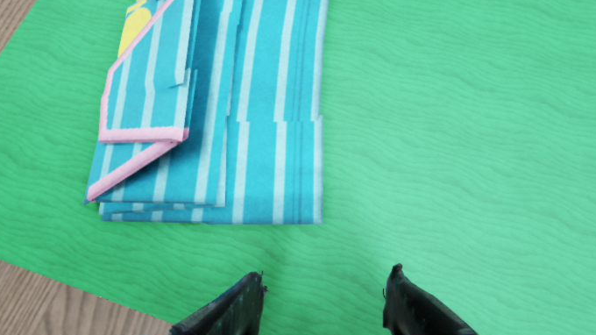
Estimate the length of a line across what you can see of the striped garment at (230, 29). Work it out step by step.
Physical size ≈ 14.3 cm
Endpoints: (124, 22), (324, 36)
Apparent size = √((324 − 124)² + (36 − 22)²) = 200 px
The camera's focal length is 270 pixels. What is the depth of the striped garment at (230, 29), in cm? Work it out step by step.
Depth = focal length × physical size ÷ apparent size = 270 × 14.3 ÷ 200 = 19.3 cm
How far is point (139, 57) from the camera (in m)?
0.171
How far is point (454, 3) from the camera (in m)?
0.219
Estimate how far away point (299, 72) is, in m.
0.200
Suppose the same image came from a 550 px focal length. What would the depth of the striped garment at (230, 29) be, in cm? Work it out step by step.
Depth = focal length × physical size ÷ apparent size = 550 × 14.3 ÷ 200 = 39.3 cm
